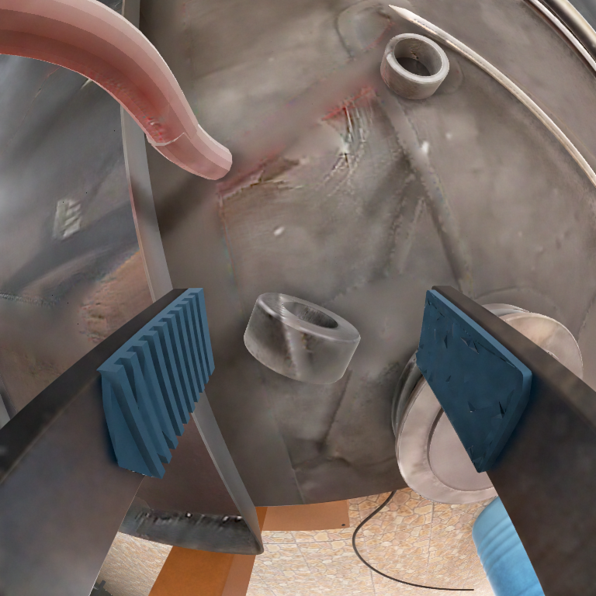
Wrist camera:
- how far the pinkish hose @ <99, 48> from the thick grey ring @ <285, 340>
Use m. Reply in plain English.
- Somewhere around 0.095 m.
- Compute the depth of the small grey ring @ <406, 42> in camera coordinates. Use m. Reply in plain English.
- About 0.093 m.
- How far does the thick grey ring @ <285, 340> lie from the point of view of this shot (m)? Reply in plain English.
- Close to 0.094 m.
- Point <454, 482> to the small grey ring @ <406, 42>, how far (m)? Reply in plain English.
- Looks like 0.209 m.
- Estimate the distance between the camera and the pinkish hose @ <99, 48>. Use m. Reply in plain English.
- Around 0.035 m.
- camera to point <348, 515> distance pls
Use m. Reply in plain English.
- Close to 0.719 m.
- What's the distance from my viewpoint to point <0, 417> (m)? Reply in plain English.
- I'd say 0.158 m.
